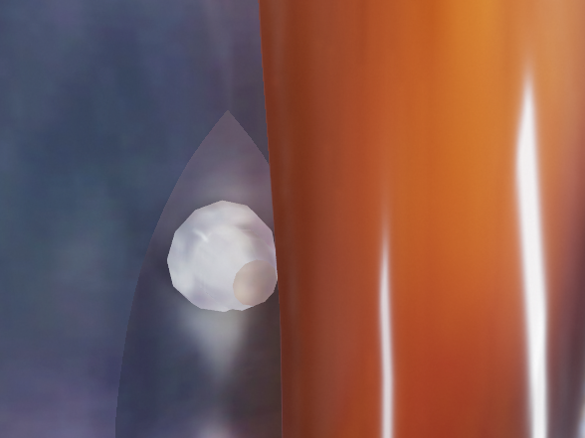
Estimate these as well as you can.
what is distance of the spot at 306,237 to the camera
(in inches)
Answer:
2.8 inches
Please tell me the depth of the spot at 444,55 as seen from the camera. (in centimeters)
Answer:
6.5 centimeters
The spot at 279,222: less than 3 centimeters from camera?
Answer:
no
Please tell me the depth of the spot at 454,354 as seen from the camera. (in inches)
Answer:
2.8 inches
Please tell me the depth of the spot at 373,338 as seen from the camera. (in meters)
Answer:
0.071 meters
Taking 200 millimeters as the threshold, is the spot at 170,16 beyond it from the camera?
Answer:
no
